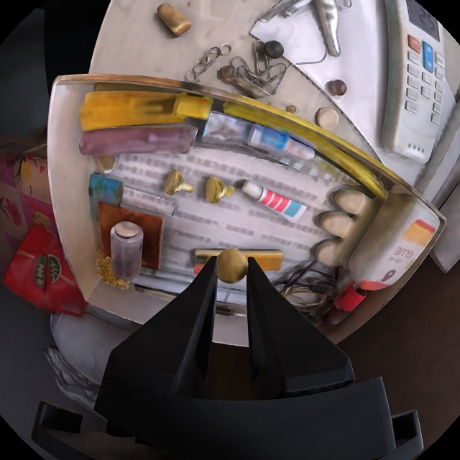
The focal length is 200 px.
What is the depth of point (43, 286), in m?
0.50
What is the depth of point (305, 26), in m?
0.07
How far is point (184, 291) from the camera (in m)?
0.07
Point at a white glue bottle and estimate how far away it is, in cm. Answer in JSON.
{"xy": [404, 226], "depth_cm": 10.9}
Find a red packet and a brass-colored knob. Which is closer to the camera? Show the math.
Red packet: at (33, 270), depth ≈ 46.4 cm
Brass-colored knob: at (228, 259), depth ≈ 9.9 cm
Compare the depths: 9.9 < 46.4
Answer: brass-colored knob
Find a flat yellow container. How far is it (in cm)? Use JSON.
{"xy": [116, 110], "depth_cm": 9.6}
